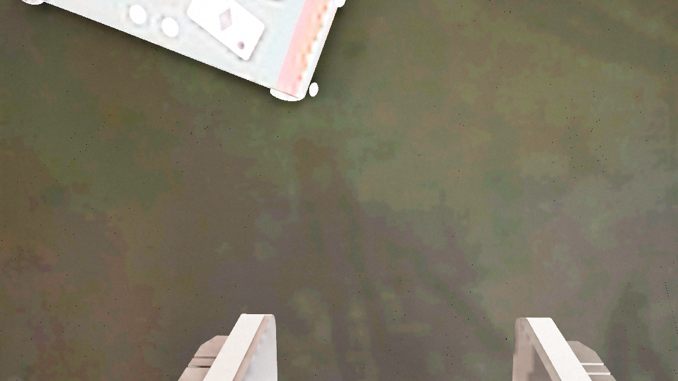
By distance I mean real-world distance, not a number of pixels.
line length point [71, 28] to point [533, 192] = 9.3 inches.
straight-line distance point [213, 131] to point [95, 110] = 2.4 inches.
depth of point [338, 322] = 13.9 inches.
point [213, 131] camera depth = 13.5 inches.
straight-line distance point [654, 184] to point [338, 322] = 6.5 inches.
